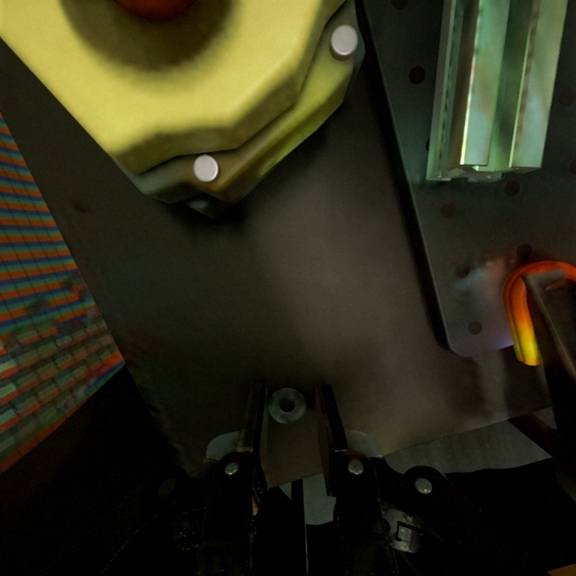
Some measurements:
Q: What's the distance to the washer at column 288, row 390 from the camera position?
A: 13.9 cm
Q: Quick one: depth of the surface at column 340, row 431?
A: 10.6 cm
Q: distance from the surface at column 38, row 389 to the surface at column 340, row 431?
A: 70.9 cm
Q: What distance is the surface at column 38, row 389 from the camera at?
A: 57.3 cm
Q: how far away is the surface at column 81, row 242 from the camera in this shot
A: 13.1 cm
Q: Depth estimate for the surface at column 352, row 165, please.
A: 12.4 cm
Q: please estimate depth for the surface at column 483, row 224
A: 11.6 cm
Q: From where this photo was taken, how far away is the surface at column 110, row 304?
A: 13.6 cm
